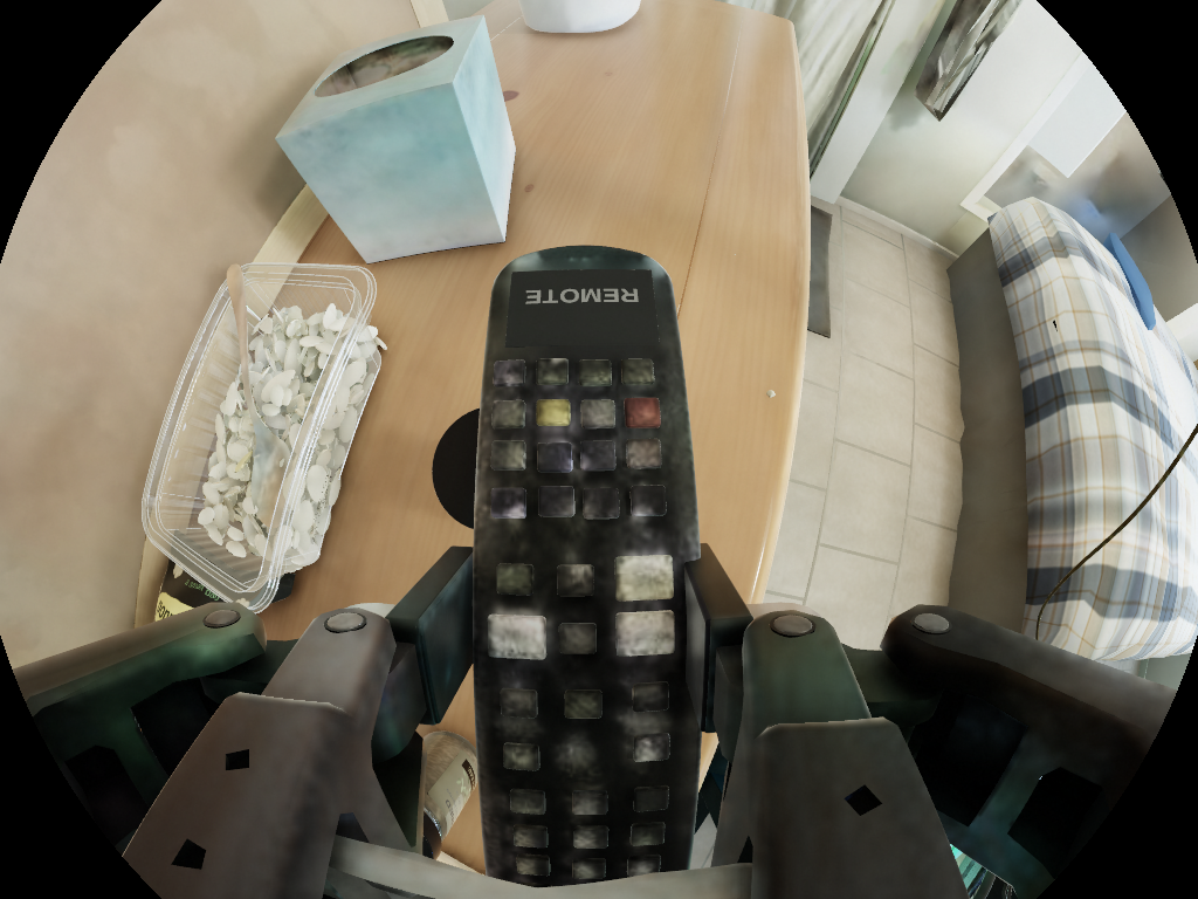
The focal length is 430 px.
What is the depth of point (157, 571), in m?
0.187
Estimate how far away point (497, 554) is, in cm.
7.8
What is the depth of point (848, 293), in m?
1.265
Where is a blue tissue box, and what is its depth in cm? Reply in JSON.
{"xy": [370, 144], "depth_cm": 16.9}
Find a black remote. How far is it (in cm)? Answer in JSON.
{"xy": [619, 427], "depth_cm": 8.5}
